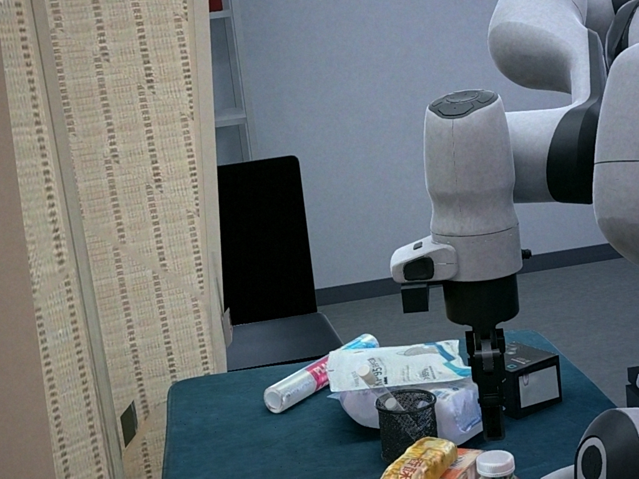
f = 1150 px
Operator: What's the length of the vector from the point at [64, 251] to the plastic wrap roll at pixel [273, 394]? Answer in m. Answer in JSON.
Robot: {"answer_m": 0.57}
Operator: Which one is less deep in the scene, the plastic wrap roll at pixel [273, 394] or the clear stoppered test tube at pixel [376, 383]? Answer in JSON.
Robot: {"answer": "clear stoppered test tube"}
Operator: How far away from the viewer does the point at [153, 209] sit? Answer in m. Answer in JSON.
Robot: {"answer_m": 2.13}
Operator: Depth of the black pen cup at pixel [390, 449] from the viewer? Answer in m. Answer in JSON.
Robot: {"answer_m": 1.65}
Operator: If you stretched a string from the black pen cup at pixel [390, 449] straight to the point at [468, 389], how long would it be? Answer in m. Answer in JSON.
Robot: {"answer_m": 0.15}
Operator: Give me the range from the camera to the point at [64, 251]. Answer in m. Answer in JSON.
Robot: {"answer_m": 1.48}
